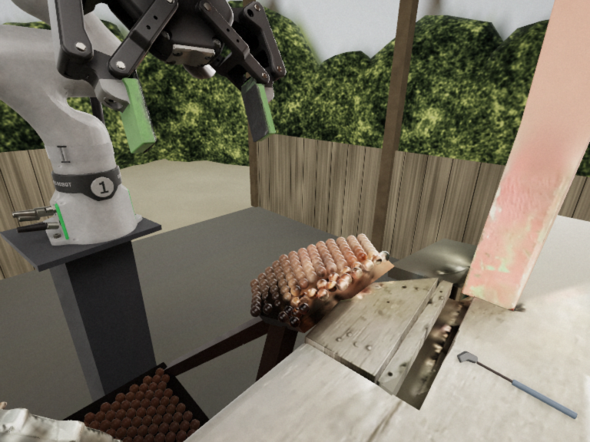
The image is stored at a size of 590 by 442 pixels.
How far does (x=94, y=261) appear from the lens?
67.9 centimetres

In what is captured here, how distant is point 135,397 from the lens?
65.3 centimetres

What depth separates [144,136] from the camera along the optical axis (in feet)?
0.594

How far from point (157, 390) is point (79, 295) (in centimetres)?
26.4

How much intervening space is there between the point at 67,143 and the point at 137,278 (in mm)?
348

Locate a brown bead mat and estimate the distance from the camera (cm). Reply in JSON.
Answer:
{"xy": [132, 430], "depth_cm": 58.6}

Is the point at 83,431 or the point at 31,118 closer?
the point at 83,431

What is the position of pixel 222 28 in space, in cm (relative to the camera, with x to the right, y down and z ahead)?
(-5.0, -13.4, 21.7)

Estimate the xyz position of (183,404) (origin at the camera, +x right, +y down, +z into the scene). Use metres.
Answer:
(-0.228, 0.376, 0.636)

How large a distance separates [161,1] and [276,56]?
0.303 feet

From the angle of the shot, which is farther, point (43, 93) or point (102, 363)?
point (102, 363)

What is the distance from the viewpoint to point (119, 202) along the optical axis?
2.192ft

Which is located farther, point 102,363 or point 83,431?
point 102,363

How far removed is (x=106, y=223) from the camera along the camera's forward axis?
0.646 metres

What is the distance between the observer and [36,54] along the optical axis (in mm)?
506

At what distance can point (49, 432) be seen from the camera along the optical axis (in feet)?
1.356

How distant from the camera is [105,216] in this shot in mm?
643

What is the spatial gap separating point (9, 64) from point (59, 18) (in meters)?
0.486
